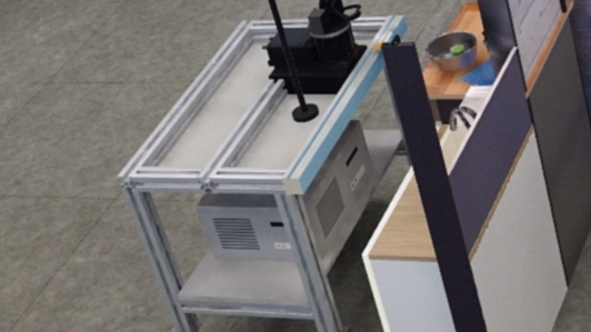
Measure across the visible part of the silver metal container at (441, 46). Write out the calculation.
True span: about 11.4 cm
Edges: (426, 52), (476, 52)
Apparent span = 476 - 426 = 50 px
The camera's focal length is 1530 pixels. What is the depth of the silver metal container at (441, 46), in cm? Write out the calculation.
Distance from the camera = focal length * true span / apparent span = 1530 * 11.4 / 50 = 348.8 cm
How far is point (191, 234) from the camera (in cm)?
394.8
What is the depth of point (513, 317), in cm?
309.0
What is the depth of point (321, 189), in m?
3.385
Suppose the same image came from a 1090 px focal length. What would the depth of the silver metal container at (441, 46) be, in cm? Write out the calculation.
Distance from the camera = focal length * true span / apparent span = 1090 * 11.4 / 50 = 248.5 cm
